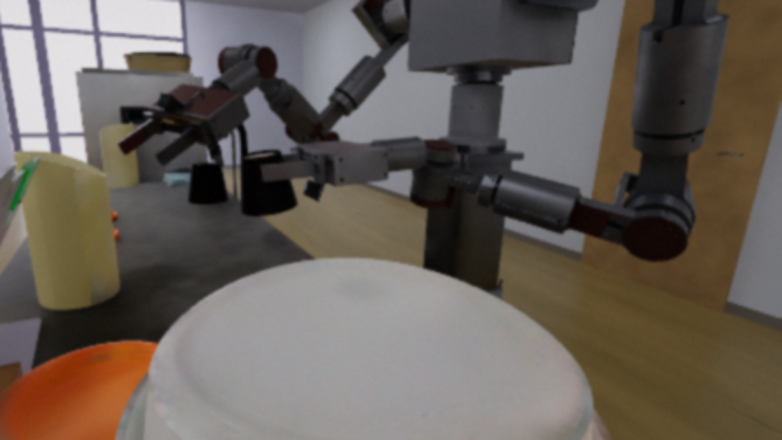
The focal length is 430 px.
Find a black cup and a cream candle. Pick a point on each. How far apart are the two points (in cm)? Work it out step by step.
Black cup: at (274, 194), depth ~ 57.5 cm
Cream candle: at (79, 254), depth ~ 39.6 cm
Difference across the image ~ 17.0 cm
Depth difference = 57.5 - 39.6 = 17.9 cm
Distance = sqrt(difference across the image**2 + depth difference**2) = sqrt(17.0**2 + 17.9**2) = 24.7 cm
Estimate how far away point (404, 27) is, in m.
1.05
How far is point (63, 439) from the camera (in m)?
0.13
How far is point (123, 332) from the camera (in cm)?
36.7
